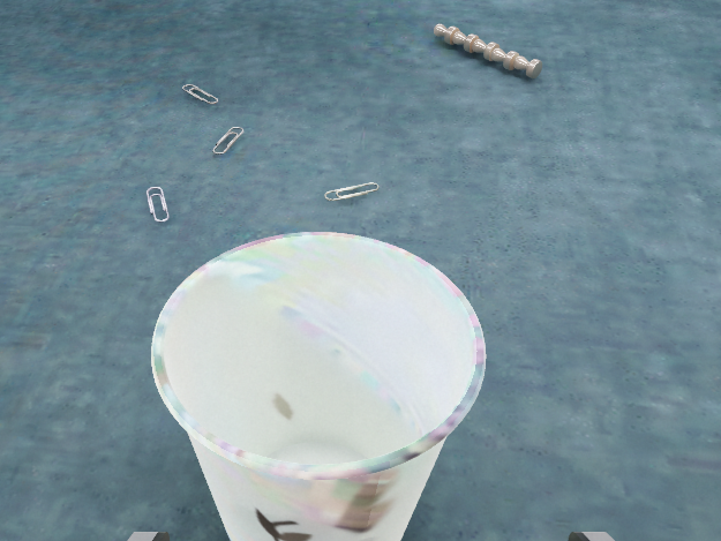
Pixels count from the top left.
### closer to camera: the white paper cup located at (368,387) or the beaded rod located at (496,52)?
white paper cup

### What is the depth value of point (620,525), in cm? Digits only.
23.5

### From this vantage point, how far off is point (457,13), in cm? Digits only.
54.7

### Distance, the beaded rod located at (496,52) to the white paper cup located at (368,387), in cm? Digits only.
31.8

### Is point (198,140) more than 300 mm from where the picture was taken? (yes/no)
Yes

